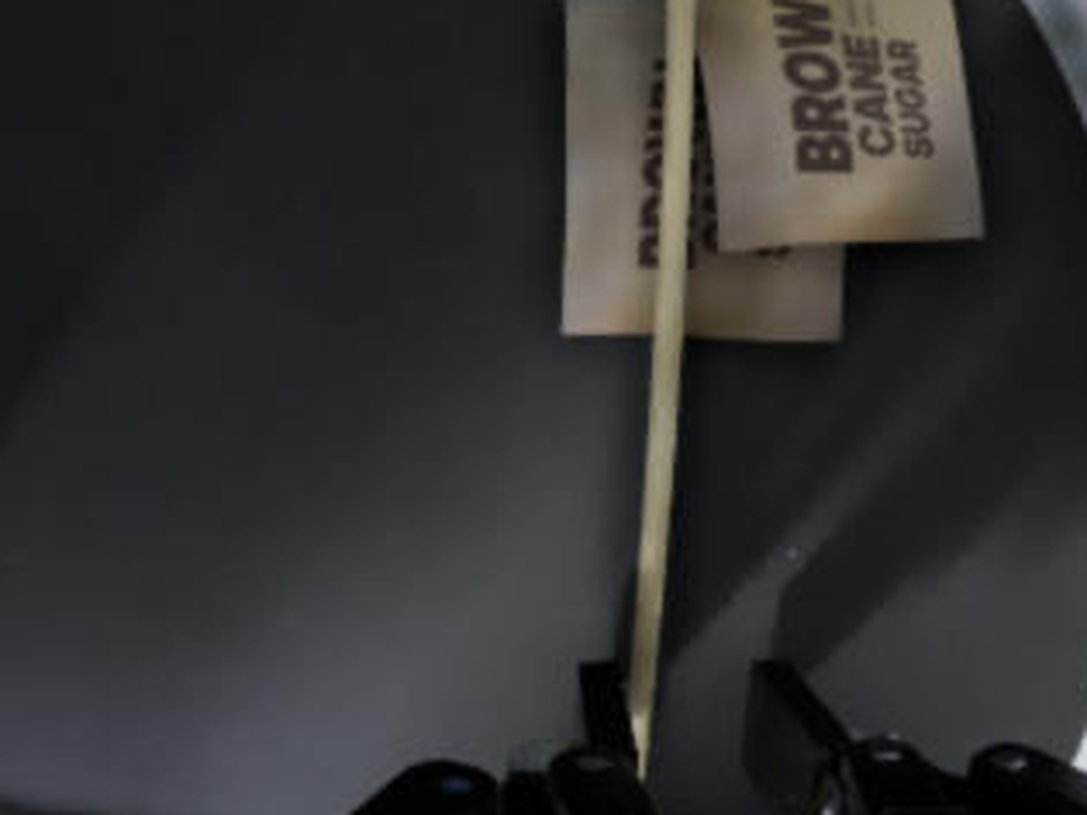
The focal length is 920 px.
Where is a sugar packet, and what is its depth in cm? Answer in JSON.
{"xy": [598, 160], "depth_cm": 14.9}
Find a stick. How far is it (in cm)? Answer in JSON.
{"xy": [684, 60], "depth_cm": 13.8}
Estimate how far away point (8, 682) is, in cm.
17.3
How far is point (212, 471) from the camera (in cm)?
16.4
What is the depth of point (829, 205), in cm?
14.8
